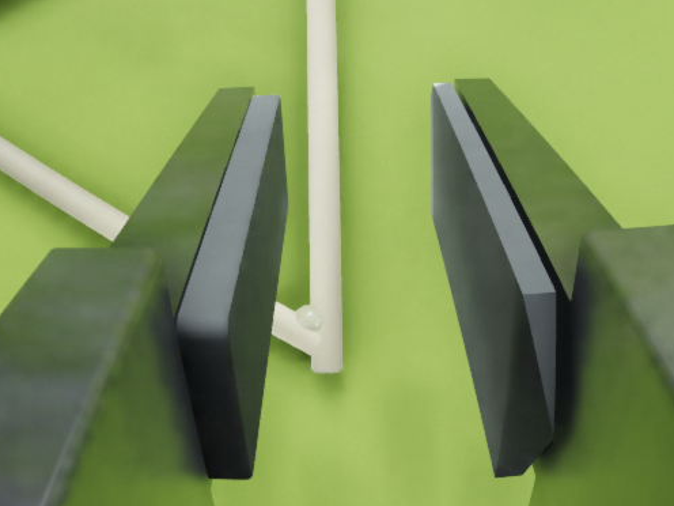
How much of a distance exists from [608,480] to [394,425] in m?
0.08

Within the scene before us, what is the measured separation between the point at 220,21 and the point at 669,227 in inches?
3.70

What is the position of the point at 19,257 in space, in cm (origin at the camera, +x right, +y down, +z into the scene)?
(-5.3, 0.2, 10.8)

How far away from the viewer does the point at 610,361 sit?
3.2 cm

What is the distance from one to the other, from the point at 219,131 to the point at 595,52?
77mm

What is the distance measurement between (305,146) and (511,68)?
3.7 centimetres

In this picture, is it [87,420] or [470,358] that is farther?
[470,358]

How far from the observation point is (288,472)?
0.11 meters

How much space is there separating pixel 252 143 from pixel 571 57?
7.3 cm

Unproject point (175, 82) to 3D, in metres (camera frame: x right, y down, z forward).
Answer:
(-0.027, -0.028, 0.111)

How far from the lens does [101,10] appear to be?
11.2 centimetres

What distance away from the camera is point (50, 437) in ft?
0.08

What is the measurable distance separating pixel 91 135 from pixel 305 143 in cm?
3.6

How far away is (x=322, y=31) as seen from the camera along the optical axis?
0.351 feet

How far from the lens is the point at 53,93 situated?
0.362 ft

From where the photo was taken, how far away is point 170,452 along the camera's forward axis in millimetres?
37

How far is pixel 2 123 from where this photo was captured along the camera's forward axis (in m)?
0.11

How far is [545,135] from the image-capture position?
11.0cm

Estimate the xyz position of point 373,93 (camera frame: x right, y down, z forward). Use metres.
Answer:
(0.006, -0.026, 0.111)
